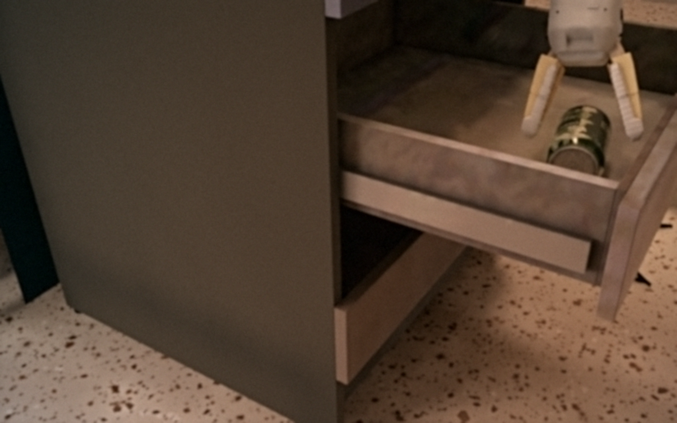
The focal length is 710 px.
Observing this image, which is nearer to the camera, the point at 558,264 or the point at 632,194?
the point at 632,194

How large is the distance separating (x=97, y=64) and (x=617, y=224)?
0.66 meters

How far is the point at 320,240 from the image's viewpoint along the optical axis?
2.747 feet

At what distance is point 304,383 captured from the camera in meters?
0.99

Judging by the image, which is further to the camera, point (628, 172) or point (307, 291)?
point (307, 291)

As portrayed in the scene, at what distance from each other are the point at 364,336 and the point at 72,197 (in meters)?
0.52

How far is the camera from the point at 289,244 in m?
0.87

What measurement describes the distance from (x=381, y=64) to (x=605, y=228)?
618 mm

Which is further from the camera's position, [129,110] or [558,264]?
[129,110]

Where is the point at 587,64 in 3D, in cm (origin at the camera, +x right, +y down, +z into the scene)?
(29.5, -17.4, 83.9)

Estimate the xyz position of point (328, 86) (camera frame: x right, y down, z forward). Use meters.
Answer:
(-0.011, -0.128, 0.727)

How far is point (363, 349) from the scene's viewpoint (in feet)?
3.12

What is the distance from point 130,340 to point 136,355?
0.144 ft

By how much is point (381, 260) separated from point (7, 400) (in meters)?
0.64

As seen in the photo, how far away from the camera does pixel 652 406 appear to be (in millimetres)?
1068

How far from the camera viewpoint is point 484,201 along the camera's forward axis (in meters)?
0.72

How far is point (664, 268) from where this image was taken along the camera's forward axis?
1.36m

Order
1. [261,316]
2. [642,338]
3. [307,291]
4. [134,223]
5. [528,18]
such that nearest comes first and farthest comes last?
[307,291] < [261,316] < [134,223] < [528,18] < [642,338]

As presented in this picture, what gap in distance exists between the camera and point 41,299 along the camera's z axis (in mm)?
1318

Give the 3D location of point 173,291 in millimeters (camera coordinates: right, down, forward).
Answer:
(-249, 120, 1069)

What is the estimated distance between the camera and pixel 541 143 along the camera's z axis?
36.66 inches

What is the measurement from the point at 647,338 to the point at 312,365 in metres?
0.60

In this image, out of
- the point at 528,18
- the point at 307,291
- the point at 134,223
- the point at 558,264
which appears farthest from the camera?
the point at 528,18
